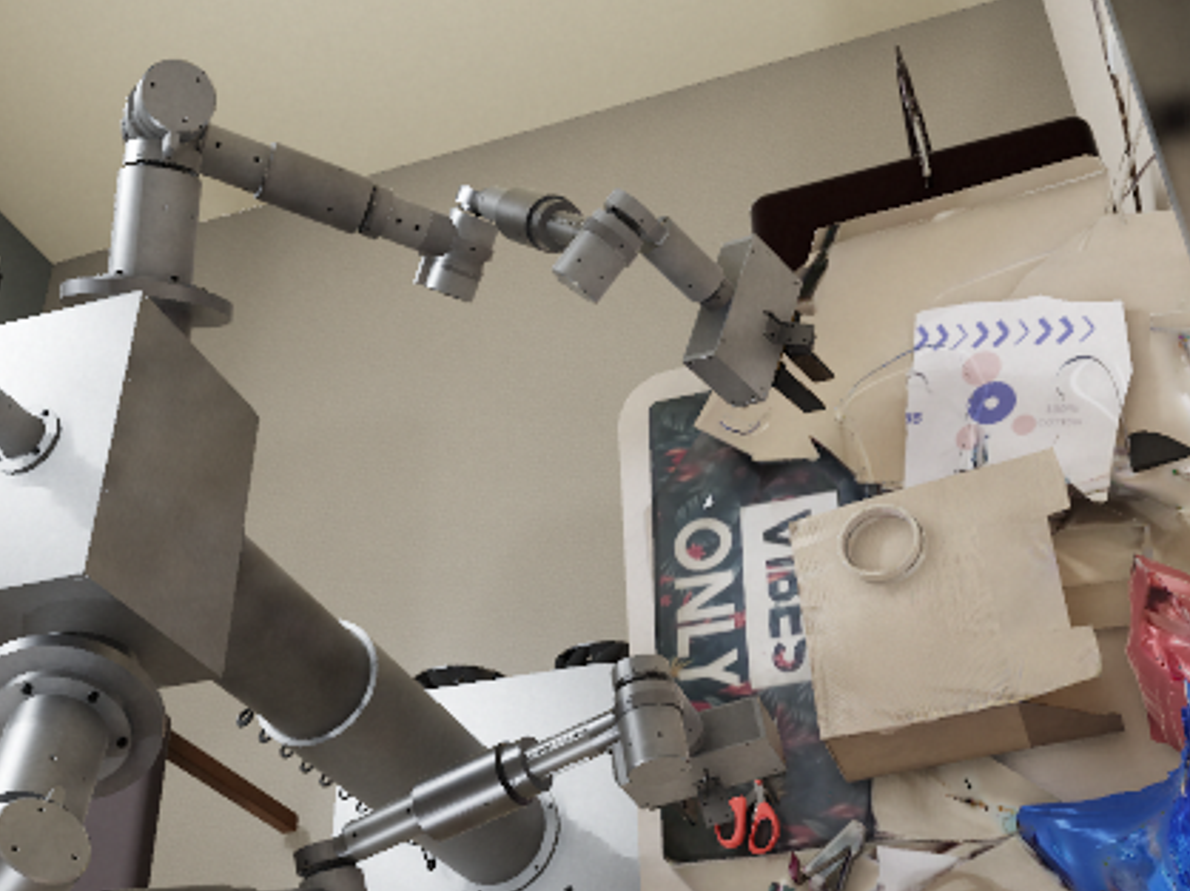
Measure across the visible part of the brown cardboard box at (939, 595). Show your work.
Physical span ~ 28.2 cm
Edge pixels: (913, 487), (978, 757)
Apparent span = sqrt((978 - 913)**2 + (757 - 487)**2) = 278 px
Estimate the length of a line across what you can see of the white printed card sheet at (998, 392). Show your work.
Physical span ~ 25.8 cm
Edge pixels: (905, 385), (1124, 402)
Apparent span = sqrt((1124 - 905)**2 + (402 - 385)**2) = 220 px
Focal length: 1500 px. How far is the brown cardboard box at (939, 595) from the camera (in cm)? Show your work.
Distance from the camera = focal length * physical span / apparent span = 1500 * 28.2 / 278 = 152.2 cm
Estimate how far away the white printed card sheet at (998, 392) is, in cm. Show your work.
Distance from the camera = focal length * physical span / apparent span = 1500 * 25.8 / 220 = 175.9 cm
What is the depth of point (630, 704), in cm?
123.6
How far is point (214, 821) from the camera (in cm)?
268.3
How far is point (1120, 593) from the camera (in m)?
1.571
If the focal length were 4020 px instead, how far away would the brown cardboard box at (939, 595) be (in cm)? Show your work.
Distance from the camera = focal length * physical span / apparent span = 4020 * 28.2 / 278 = 407.8 cm
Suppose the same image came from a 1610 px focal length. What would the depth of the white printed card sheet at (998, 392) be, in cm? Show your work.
Distance from the camera = focal length * physical span / apparent span = 1610 * 25.8 / 220 = 188.8 cm
